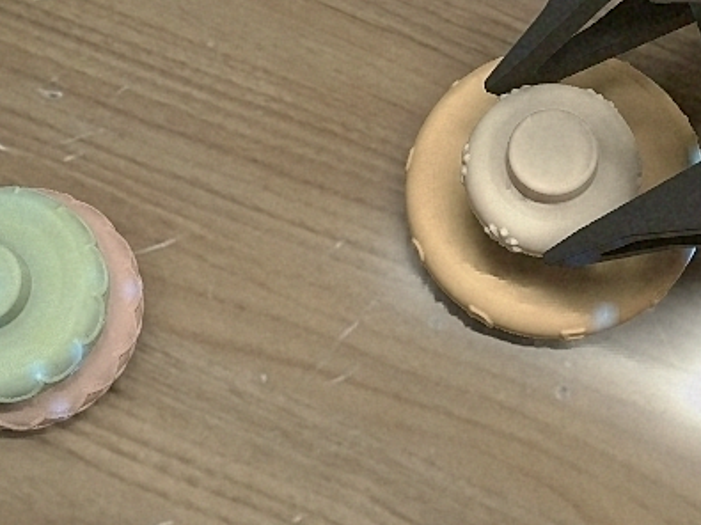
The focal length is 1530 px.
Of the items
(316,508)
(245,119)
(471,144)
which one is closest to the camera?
(471,144)

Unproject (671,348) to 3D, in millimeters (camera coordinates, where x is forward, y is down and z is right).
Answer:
(467, 27, 99)

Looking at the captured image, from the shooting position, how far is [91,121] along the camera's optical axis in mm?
510

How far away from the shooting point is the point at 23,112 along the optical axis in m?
0.514

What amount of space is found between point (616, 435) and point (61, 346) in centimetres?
16.8

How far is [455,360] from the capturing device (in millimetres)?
475

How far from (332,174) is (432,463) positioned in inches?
3.88

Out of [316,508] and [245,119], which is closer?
[316,508]

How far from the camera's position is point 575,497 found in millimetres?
460

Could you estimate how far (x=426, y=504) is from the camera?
1.529 feet

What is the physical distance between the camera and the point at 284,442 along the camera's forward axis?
0.476 meters

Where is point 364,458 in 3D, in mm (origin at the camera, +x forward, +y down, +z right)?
(472, 60, 4)

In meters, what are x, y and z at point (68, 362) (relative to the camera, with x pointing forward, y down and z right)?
(0.461, 0.030, -0.083)

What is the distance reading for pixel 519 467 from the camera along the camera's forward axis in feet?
1.525

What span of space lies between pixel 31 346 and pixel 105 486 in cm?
5.3

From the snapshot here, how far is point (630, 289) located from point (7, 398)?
18.8 cm

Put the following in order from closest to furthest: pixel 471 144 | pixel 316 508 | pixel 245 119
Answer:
pixel 471 144 < pixel 316 508 < pixel 245 119

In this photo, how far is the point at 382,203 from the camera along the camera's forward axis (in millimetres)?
491

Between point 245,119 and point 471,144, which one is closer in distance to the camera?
point 471,144

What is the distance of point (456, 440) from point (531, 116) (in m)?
0.106

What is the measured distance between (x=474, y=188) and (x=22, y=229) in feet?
0.449

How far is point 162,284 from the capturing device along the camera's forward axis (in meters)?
0.494

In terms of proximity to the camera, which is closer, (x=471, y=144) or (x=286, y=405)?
(x=471, y=144)
